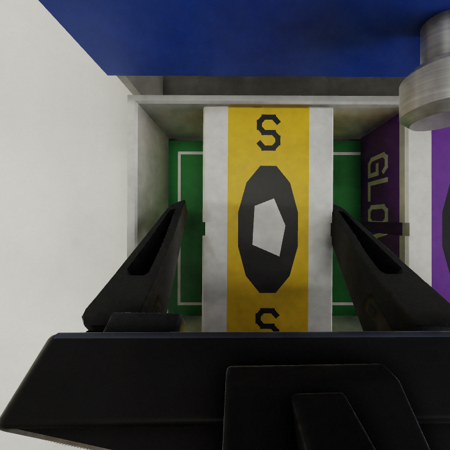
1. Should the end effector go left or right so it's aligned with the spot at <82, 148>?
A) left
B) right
A
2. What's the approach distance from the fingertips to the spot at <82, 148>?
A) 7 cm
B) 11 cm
A
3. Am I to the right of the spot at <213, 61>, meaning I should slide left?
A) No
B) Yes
B
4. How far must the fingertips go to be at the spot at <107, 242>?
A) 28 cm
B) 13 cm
B
